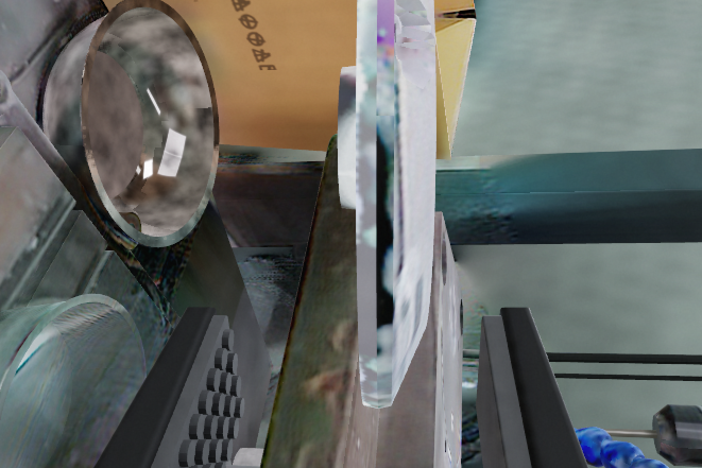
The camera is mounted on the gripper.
Do I correct left or right to get aligned with pixel (1,156)?
[A] right
[B] left
Answer:
[B]
Please report the left/right offset of the white disc at pixel (389,252) from the gripper.
Answer:
right: 0.5 cm
What advance is still needed to bring the fingertips level with the white disc at pixel (389,252)?
Answer:
1.5 cm
Tell me how to nudge the arm so it's aiming right at pixel (369,235).
Answer:
right: 0.1 cm, up: 1.4 cm
In camera terms, does the TCP go up or down to point at the white disc at pixel (389,252)?
[A] up
[B] down
Answer:
[A]
